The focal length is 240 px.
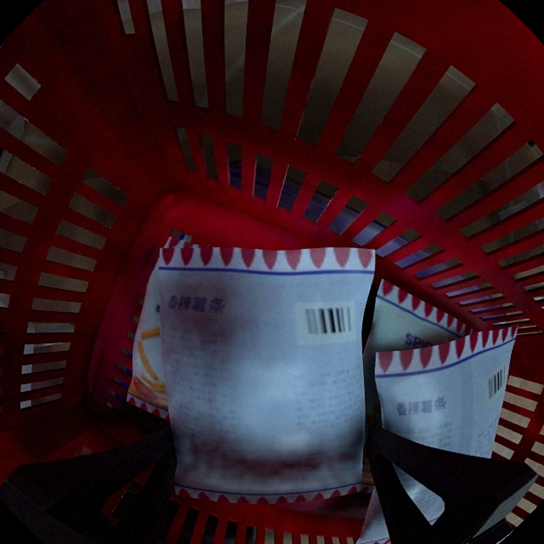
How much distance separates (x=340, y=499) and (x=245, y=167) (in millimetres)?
223

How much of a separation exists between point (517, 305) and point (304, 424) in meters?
0.12

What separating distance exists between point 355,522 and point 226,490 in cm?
13.2

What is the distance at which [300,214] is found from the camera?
0.11 meters

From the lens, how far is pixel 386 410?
8.7 cm

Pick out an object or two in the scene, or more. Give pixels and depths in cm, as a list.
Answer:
- red basket (84, 109): 6.2 cm
- white snack bags (261, 339): 8.7 cm

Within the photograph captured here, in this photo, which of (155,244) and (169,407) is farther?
(155,244)

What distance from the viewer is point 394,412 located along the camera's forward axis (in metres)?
0.09

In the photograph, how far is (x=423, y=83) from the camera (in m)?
0.03

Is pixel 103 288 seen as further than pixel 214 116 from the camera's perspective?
Yes

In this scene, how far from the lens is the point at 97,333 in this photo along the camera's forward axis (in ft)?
0.41

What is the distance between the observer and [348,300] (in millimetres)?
99

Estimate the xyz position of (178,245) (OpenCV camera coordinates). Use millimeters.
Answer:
(-52, -15, 127)

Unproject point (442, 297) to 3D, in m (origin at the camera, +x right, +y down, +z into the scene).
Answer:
(0.101, 0.015, 0.119)

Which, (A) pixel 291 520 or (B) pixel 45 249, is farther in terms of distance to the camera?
(A) pixel 291 520

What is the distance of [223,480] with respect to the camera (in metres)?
0.08

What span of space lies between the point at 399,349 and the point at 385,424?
4.0cm

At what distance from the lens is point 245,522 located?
98 mm
